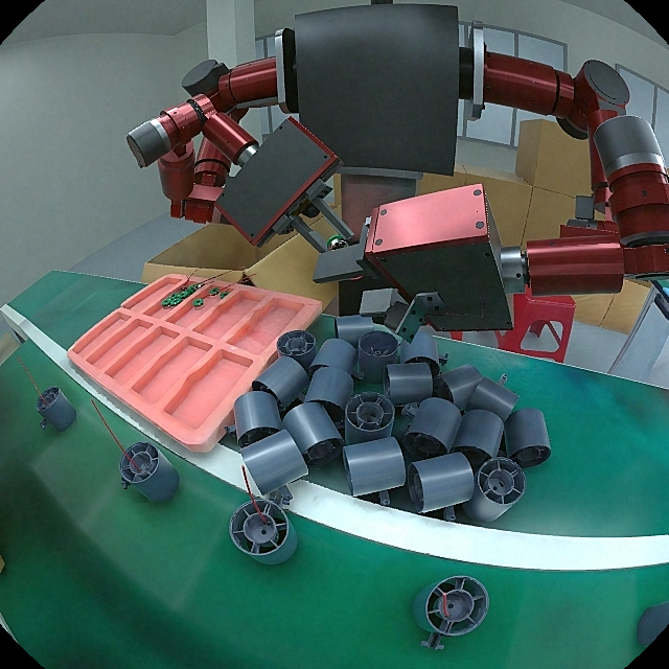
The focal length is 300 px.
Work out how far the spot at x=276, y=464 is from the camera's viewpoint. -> 27 centimetres
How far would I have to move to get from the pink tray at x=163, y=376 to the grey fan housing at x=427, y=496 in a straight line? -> 39 centimetres
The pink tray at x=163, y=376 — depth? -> 41 centimetres
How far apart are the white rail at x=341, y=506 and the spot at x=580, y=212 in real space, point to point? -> 54 centimetres
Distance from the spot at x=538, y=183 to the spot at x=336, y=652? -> 192 centimetres
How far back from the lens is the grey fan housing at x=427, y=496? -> 24 centimetres
